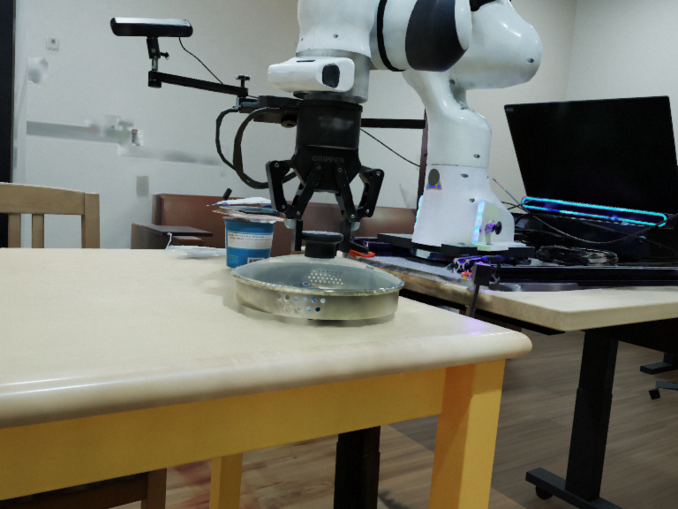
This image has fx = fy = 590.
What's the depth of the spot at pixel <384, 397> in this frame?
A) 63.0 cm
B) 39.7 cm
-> A
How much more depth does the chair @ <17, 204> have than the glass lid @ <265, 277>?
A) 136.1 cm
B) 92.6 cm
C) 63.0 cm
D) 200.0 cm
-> C
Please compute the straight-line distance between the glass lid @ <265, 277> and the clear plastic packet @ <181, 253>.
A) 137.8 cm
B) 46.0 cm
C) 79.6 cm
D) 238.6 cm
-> B
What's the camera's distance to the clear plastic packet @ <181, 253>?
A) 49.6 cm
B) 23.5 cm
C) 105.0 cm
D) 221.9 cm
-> C
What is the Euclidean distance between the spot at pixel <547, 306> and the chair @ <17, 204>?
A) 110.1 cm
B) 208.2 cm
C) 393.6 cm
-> A
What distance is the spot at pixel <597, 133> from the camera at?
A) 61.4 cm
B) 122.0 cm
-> B
